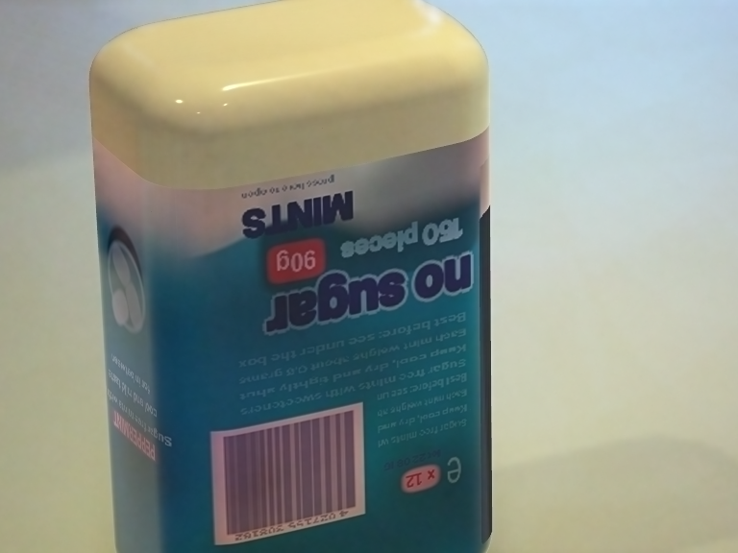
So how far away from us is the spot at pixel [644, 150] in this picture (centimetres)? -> 72.2 centimeters
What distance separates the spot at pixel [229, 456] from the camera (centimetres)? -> 50.2 centimeters
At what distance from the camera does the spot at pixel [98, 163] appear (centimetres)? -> 50.6 centimeters
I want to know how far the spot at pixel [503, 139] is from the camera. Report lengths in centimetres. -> 73.0 centimeters
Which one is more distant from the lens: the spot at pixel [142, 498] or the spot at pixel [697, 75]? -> the spot at pixel [697, 75]
